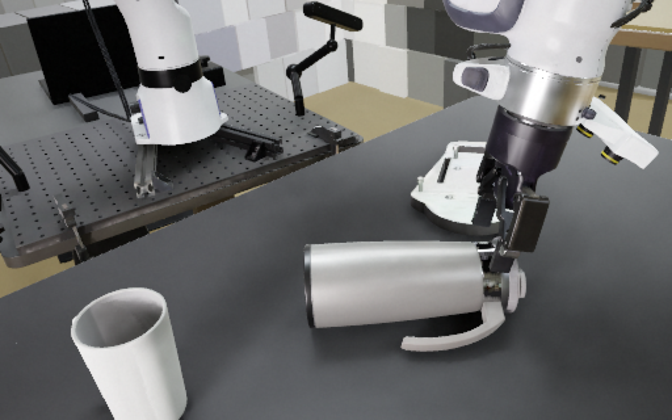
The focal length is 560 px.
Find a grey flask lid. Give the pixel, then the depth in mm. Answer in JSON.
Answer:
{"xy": [516, 280], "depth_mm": 605}

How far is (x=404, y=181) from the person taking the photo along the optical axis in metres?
0.954

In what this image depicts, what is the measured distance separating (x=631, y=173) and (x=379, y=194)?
414 mm

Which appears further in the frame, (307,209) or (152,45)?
(152,45)

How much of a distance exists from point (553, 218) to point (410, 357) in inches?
13.87

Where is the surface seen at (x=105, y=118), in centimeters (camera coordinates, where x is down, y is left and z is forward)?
(-22.8, 57.6, 139.7)

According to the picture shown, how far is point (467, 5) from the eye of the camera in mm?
526

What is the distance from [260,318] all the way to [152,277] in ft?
0.618

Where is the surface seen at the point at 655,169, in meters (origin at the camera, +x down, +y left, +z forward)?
(-0.066, -0.527, 0.921)

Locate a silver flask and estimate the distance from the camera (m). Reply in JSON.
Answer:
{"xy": [365, 294], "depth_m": 0.603}

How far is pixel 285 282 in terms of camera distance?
739mm

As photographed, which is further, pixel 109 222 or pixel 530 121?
pixel 109 222

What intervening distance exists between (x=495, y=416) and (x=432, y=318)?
0.148 m

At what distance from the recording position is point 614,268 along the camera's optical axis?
2.333ft

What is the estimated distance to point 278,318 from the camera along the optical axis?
2.230ft

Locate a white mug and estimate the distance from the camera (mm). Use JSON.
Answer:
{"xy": [135, 356], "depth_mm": 487}

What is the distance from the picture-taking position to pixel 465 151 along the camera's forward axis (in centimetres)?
101.6

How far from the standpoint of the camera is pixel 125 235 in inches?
62.49

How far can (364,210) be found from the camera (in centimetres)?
88.2

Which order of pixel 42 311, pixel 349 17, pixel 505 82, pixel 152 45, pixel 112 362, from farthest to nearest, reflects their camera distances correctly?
pixel 349 17 → pixel 152 45 → pixel 42 311 → pixel 505 82 → pixel 112 362
